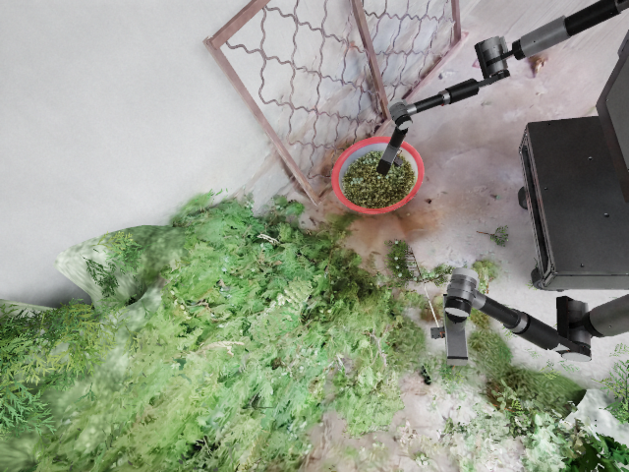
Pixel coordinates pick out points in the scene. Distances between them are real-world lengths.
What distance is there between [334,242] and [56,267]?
987mm

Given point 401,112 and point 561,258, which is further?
point 401,112

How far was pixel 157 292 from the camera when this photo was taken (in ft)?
3.943

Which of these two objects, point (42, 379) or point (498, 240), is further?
point (498, 240)

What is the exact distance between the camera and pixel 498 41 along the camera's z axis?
1206 mm

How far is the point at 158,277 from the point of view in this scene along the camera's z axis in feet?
4.077

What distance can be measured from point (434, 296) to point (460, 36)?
4.397ft

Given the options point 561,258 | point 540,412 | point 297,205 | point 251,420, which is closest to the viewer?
point 561,258

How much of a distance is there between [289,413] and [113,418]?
1.776 feet

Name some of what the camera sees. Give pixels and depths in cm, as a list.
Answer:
- green leafy vegetation [287,389]: 126.6 cm
- red bowl [411,157]: 159.2 cm
- metal gate [241,17]: 106.9 cm
- green branch [442,270]: 142.2 cm

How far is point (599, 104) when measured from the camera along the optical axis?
96.9cm

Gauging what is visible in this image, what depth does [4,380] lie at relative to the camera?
98.5 cm

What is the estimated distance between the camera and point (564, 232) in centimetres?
101.7

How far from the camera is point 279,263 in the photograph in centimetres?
143.9

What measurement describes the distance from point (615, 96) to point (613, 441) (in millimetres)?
904

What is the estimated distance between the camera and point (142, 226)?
1311mm

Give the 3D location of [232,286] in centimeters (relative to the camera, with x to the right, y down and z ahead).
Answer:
(-28.4, 17.5, 131.9)

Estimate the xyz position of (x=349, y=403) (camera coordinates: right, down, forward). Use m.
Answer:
(0.119, 0.569, 1.296)
